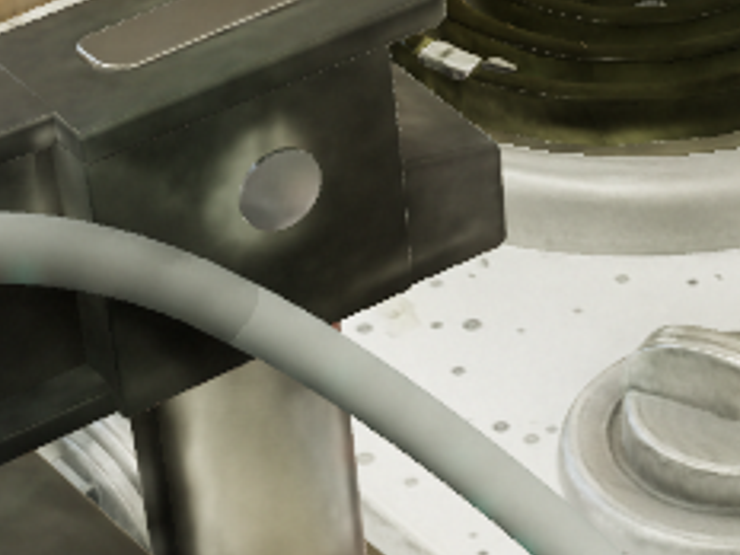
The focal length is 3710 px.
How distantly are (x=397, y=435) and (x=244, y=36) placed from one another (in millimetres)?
31

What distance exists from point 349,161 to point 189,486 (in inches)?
1.23

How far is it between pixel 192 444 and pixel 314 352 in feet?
0.07

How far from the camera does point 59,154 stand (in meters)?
0.27

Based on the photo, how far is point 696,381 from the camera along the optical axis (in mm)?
537

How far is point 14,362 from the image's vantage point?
0.28m

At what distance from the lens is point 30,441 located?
0.901ft

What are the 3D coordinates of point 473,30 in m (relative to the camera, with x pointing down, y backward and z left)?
(-0.041, -0.614, -0.017)

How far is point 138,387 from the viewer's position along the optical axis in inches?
10.89

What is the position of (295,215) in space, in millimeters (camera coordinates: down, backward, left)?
(-5, -276, 6)

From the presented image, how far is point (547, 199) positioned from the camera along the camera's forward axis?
0.59m

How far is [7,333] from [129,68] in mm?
22

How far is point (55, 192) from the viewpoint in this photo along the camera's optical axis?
0.27m

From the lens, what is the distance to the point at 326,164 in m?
0.28

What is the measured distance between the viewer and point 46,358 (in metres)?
0.28

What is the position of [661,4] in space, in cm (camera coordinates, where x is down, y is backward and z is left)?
(-4.5, -61.5, -4.8)
